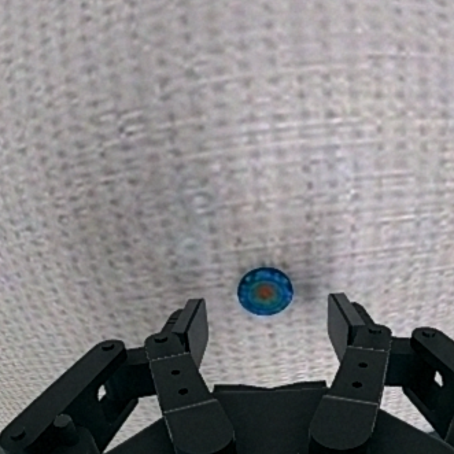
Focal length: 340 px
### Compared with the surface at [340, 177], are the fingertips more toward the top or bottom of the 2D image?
Bottom.

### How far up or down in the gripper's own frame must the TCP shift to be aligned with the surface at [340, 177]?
6.3 centimeters up.

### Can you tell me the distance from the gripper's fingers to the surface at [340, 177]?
7.3 centimeters.

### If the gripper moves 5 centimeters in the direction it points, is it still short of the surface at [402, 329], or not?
No.

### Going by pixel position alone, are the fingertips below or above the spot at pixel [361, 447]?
Above.

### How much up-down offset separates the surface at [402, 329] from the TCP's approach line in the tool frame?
2.8 centimeters down.

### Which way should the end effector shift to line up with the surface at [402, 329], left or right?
Right.

